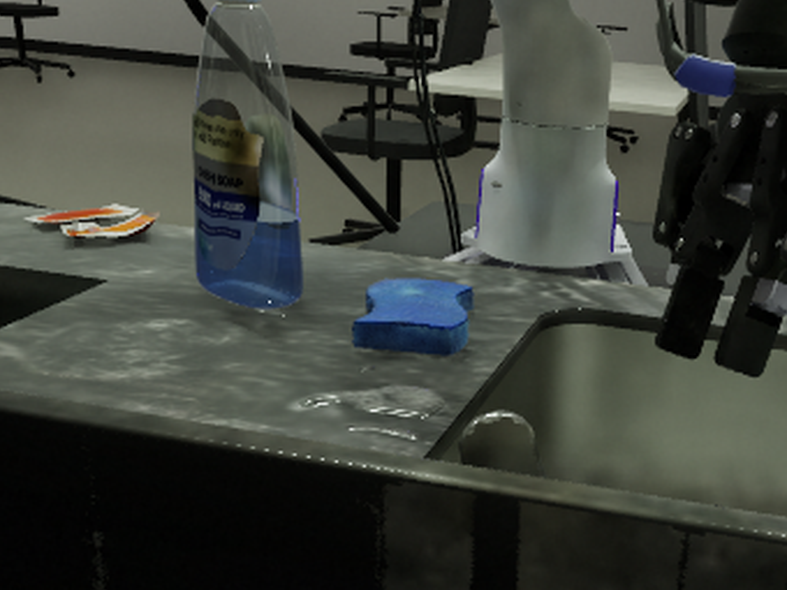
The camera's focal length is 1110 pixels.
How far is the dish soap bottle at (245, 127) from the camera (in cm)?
76.7
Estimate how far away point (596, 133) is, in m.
1.13
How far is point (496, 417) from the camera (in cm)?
39.4
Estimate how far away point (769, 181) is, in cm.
43.6
